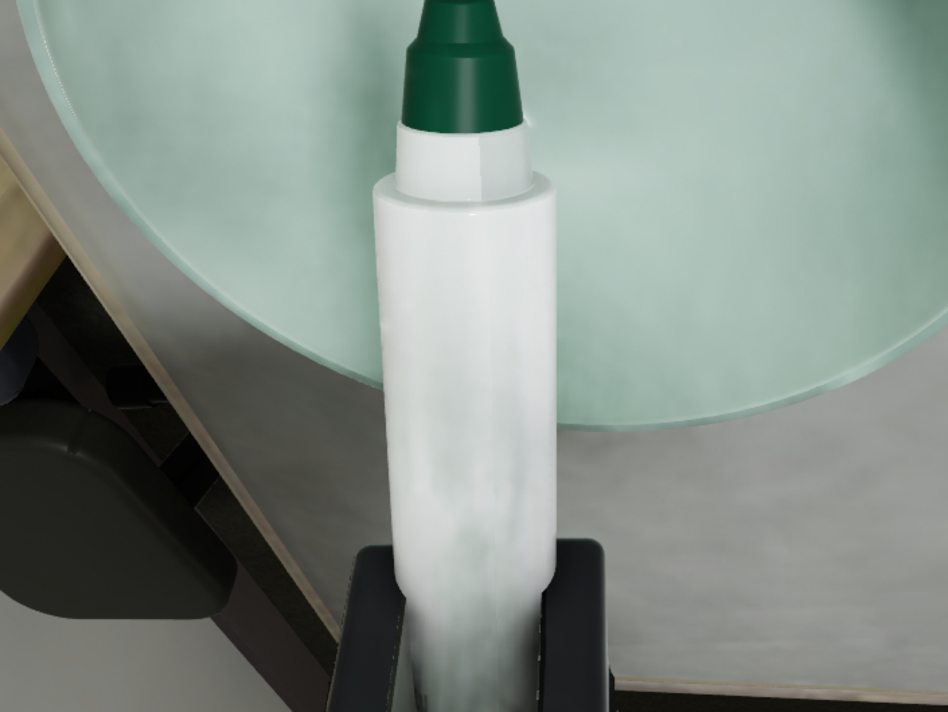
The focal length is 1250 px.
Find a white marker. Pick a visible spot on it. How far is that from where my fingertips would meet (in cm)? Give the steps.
Where the fingertips would meet: pixel (481, 608), depth ≈ 15.4 cm
White marker: pixel (453, 374), depth ≈ 12.1 cm
Forward = object depth - fingertip depth = 12.1 - 15.4 = -3.3 cm
Right of the fingertips ≈ -0.1 cm
Down from the fingertips ≈ -2.6 cm
Distance = √(forward² + right² + down²) = √((-3.3)² + (-0.1)² + (-2.6)²) = 4.2 cm
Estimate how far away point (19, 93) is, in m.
0.288
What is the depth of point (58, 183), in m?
0.311
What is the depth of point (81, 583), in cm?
126.1
